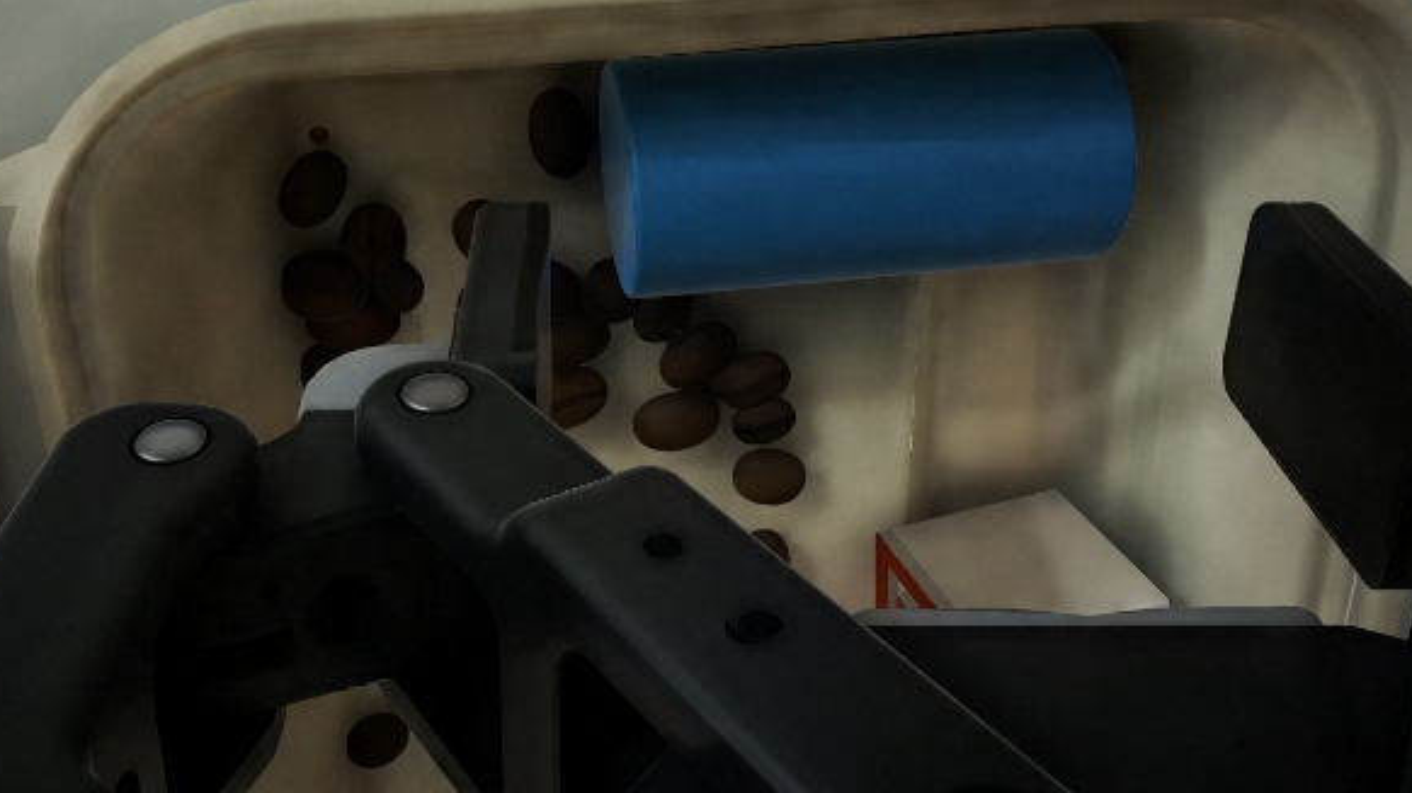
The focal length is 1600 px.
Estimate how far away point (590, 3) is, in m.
0.153
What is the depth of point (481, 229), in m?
0.150
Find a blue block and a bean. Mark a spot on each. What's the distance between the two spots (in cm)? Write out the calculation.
Blue block: at (915, 120), depth ≈ 18.2 cm
Bean: at (367, 238), depth ≈ 20.0 cm
Offset across the image ≈ 6.7 cm
Depth offset = 20.0 - 18.2 = 1.8 cm
Total distance = √(offset across the image² + depth offset²) = √(6.7² + 1.8²) = 6.9 cm
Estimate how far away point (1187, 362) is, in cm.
21.3
